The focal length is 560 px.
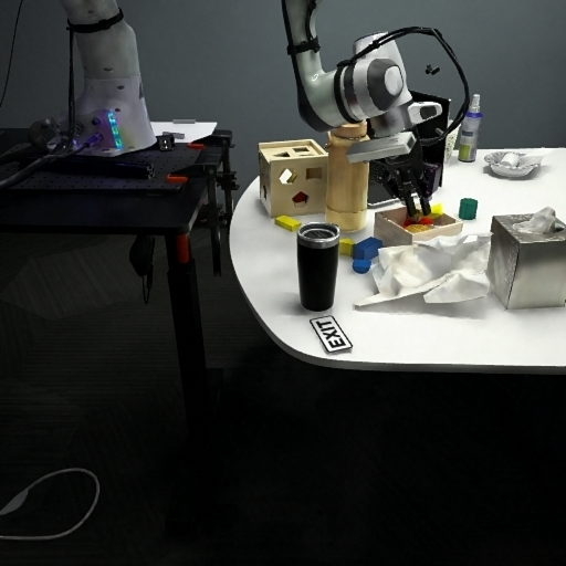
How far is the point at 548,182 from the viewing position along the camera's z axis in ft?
4.992

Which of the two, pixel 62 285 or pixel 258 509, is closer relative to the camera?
pixel 258 509

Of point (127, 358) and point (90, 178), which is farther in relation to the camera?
point (127, 358)

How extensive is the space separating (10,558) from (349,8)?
2423 mm

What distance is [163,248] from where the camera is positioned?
286.7 centimetres

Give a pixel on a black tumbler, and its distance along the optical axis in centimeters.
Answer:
(321, 295), 95.4 centimeters

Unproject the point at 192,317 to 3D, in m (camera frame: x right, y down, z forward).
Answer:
(-0.222, 0.086, 1.390)

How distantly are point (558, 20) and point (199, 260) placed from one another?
6.489 feet

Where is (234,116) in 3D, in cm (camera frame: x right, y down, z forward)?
(-23.6, -81.6, 276.5)

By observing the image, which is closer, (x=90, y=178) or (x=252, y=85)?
(x=90, y=178)

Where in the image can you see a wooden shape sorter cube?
(310, 184)

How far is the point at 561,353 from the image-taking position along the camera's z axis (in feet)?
2.849

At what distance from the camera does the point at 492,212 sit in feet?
4.425

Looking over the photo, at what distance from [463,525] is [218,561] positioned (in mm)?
627

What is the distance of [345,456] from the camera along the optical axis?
1.653 meters

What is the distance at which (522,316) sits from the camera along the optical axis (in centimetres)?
95.8

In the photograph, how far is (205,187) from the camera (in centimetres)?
112.4

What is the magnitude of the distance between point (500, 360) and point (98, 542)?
1.108m

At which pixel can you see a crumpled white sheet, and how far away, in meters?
(441, 262), 1.011 meters

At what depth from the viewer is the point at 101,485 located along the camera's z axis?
61.78 inches
